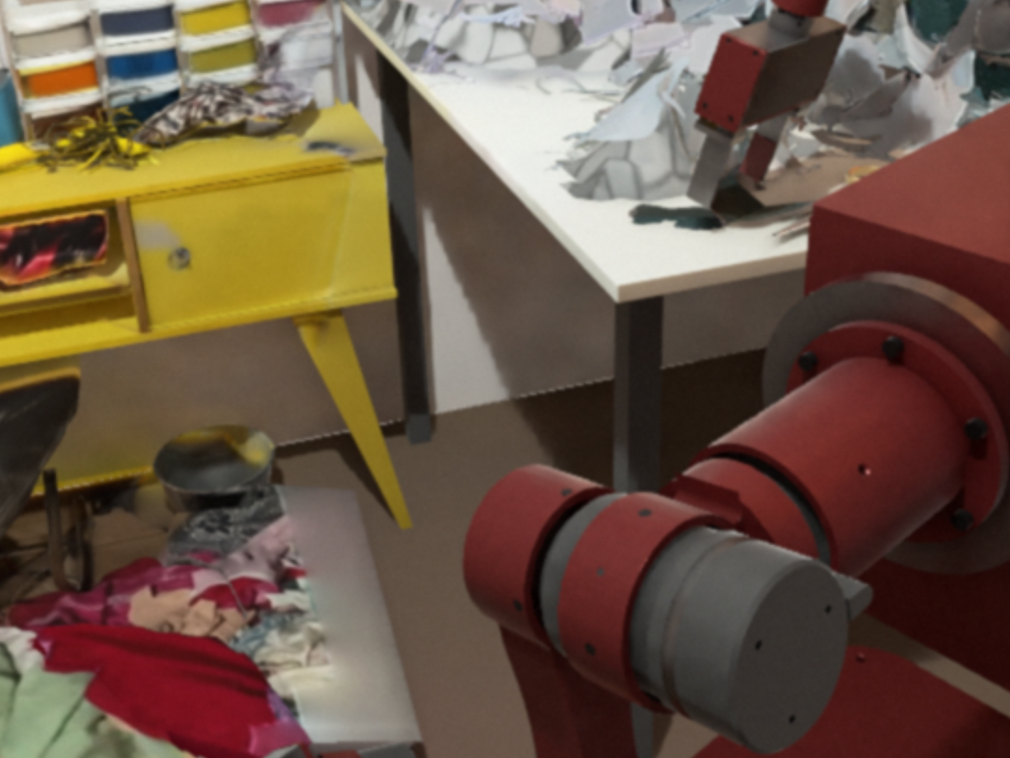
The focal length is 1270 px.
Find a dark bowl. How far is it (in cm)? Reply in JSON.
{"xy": [217, 451], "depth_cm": 228.5}
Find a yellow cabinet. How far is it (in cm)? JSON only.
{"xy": [290, 223], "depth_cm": 187.1}
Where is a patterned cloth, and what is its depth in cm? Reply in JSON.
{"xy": [201, 113], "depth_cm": 190.7}
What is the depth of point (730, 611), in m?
0.520
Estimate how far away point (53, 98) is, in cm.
191.9
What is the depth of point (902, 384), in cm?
66.6
